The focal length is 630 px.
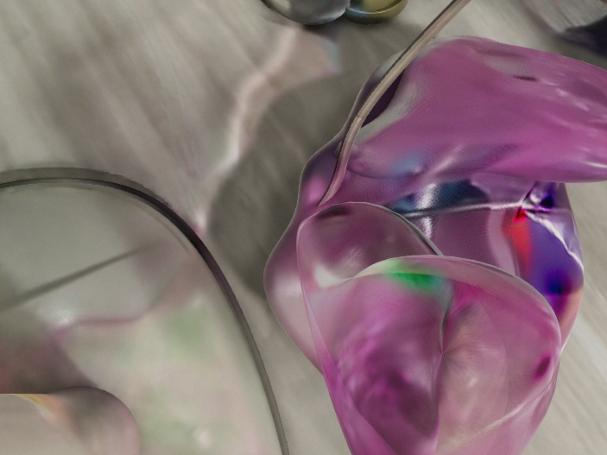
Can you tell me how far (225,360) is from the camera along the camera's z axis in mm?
382

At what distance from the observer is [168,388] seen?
1.180 feet

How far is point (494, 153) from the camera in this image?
1.056ft

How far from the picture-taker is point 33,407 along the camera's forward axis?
0.264m

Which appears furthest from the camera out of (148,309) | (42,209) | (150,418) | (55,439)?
(42,209)

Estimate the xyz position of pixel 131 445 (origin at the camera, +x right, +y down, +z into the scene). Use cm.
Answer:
(-8.9, 11.4, 33.7)

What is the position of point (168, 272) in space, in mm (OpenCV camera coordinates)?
(-83, 28, 394)

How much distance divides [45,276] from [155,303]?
0.067 meters

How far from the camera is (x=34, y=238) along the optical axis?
0.397m

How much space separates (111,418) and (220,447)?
0.211ft

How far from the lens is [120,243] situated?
15.62 inches

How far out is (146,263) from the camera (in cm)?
39.2

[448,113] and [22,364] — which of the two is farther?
[22,364]

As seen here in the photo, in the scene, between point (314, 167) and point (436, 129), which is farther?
point (314, 167)

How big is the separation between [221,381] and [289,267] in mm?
84

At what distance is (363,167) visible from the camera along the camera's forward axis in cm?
34.2

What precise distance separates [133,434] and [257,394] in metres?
0.076
